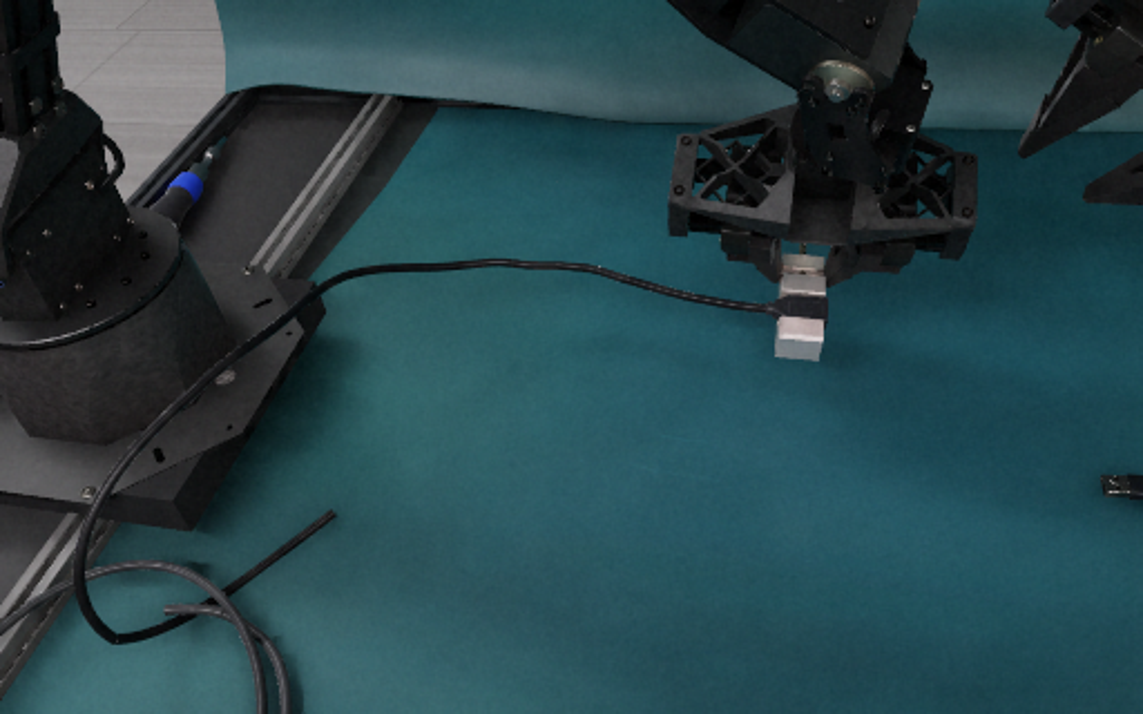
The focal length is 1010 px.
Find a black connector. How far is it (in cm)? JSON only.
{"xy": [789, 302], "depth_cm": 58.4}
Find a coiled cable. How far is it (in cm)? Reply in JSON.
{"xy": [177, 570], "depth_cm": 53.3}
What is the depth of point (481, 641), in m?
0.504
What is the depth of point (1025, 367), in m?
0.595
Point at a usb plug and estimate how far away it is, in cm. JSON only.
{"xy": [1126, 483], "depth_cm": 52.1}
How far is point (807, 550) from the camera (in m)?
0.521
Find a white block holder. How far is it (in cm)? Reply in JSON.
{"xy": [809, 344], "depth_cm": 57.1}
